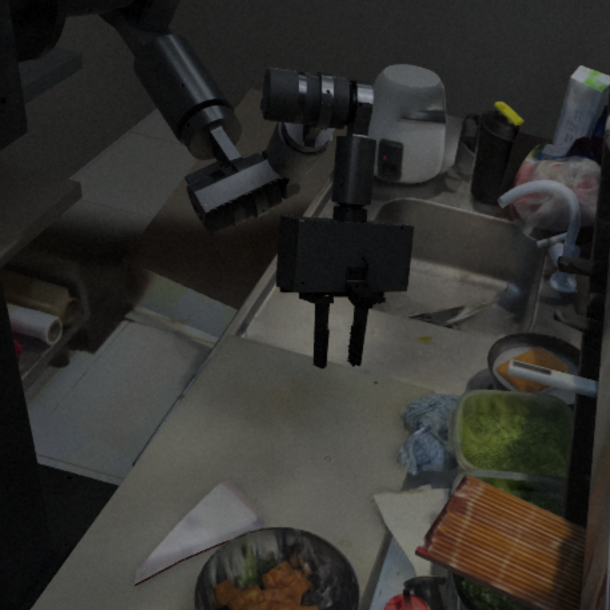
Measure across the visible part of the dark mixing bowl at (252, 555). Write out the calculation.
Real size ≈ 17.2 cm
Edges: (194, 599), (359, 599)
Size in the image = 359 - 194 = 165 px
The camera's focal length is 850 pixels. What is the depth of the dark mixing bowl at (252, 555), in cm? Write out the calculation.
Depth = focal length · real size / size in the image = 850 · 17.2 / 165 = 88.6 cm
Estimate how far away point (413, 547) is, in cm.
104.1
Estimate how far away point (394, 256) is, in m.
1.04
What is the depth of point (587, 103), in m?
1.79
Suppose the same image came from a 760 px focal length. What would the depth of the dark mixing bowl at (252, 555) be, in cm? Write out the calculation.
Depth = focal length · real size / size in the image = 760 · 17.2 / 165 = 79.2 cm
